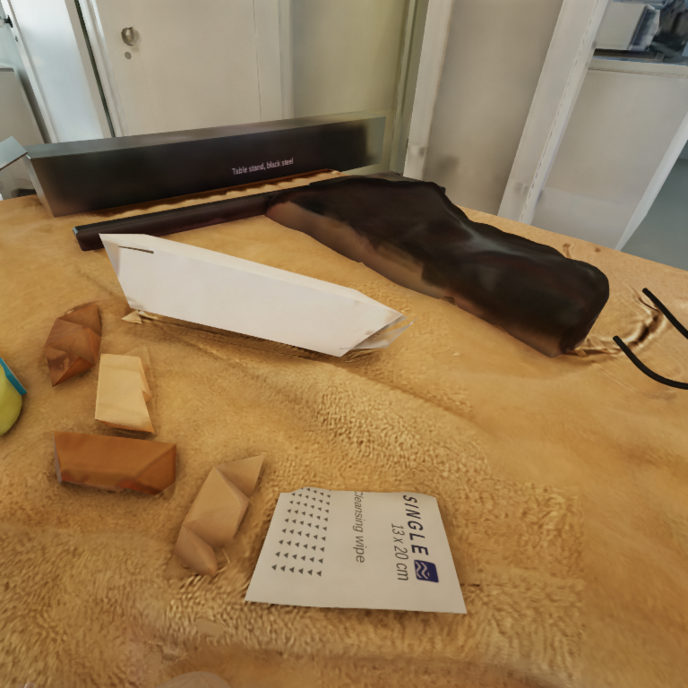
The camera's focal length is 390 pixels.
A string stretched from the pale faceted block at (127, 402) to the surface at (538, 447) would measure 23.3 centimetres.
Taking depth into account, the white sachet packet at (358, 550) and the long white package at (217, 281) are 17.2 centimetres apart.
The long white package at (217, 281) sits 24.4 centimetres from the camera.
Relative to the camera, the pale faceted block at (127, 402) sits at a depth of 21.5 centimetres.
